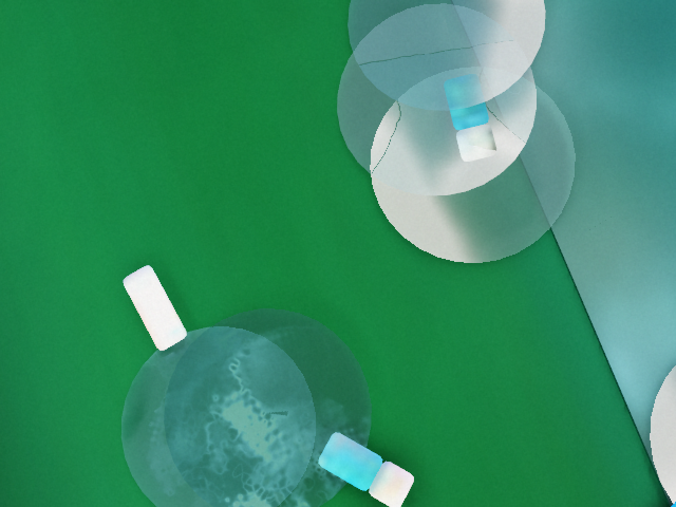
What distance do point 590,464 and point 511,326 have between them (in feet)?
0.106

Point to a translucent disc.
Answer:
[442, 86]

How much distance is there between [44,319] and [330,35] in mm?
91

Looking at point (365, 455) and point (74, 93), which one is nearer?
point (365, 455)

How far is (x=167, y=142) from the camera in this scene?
0.187 metres

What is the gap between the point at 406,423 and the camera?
173 mm

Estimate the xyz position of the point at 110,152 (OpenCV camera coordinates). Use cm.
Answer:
(-5.2, -2.3, 18.8)

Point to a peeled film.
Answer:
(310, 417)

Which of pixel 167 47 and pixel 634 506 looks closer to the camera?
pixel 634 506

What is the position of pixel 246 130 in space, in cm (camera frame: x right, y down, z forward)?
(-2.1, -2.8, 18.6)

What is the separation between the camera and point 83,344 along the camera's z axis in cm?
18.1

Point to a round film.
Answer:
[148,448]

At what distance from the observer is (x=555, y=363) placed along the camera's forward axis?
17.3 cm

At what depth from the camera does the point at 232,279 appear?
18.1cm

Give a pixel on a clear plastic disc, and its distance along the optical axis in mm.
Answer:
(531, 190), 176 mm

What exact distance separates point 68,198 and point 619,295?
12.4 centimetres

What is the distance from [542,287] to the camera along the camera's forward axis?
0.576 feet

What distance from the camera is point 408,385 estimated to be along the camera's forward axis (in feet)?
0.572

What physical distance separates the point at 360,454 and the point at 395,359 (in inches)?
0.84

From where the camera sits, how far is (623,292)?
17.2 cm
